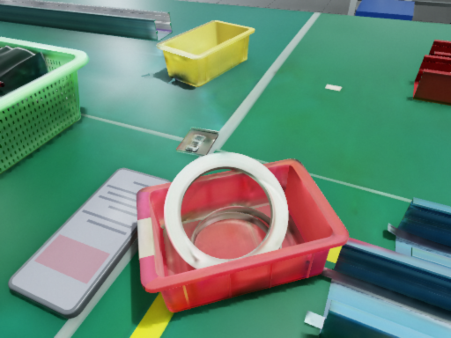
[request] How far is the white tape roll at (185, 180) from where the picture was taken (cm)?
[reply] I'd estimate 26.7 cm.
[request] Who is nearer to the camera, the grey metal rail at (85, 14) or the small square plate at (196, 141)?
[reply] the small square plate
[request] Give me the direct distance from the green plastic basket at (59, 53) to the white tape roll at (185, 180). (in cm)
[reply] About 29.3 cm apart.
[request] From where this photo was taken, how far away is the yellow container at (187, 55) (cm)?
[reply] Roughly 47.9 cm from the viewpoint.
[request] Camera-to-green plastic basket at (59, 53) range (cm)?
[reply] It's about 42.1 cm away.
